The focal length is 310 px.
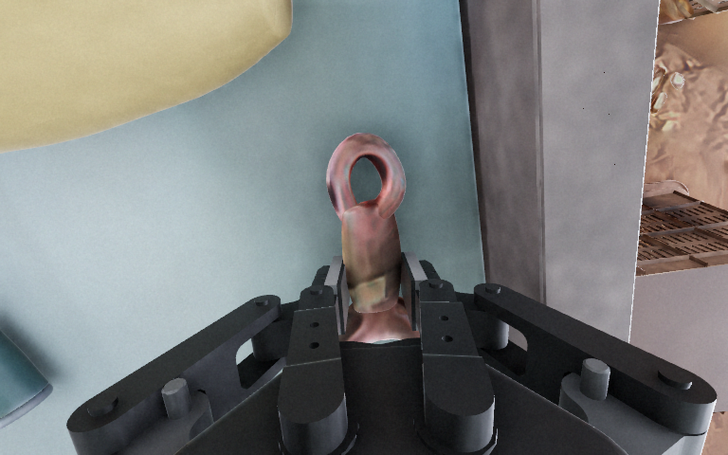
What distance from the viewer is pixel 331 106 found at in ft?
0.496

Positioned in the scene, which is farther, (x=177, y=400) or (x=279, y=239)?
(x=279, y=239)

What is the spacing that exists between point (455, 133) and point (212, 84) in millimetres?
109

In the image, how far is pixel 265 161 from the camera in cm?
16.1

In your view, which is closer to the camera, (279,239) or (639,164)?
(639,164)

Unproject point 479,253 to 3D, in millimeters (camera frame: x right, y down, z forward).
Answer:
(66, 15, 177)

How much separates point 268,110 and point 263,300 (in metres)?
0.095

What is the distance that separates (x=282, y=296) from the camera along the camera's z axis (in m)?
0.188

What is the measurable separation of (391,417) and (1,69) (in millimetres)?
129

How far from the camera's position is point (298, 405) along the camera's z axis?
0.054 m

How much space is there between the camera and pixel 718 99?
2.033ft

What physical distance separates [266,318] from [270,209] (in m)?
0.081

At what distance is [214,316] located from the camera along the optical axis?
0.634 feet

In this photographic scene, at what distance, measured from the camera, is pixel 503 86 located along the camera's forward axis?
4.62 inches

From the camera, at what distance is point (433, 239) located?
174 mm

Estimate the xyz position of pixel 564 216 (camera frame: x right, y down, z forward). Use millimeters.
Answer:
(70, -4, 108)

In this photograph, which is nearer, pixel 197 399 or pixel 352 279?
pixel 197 399
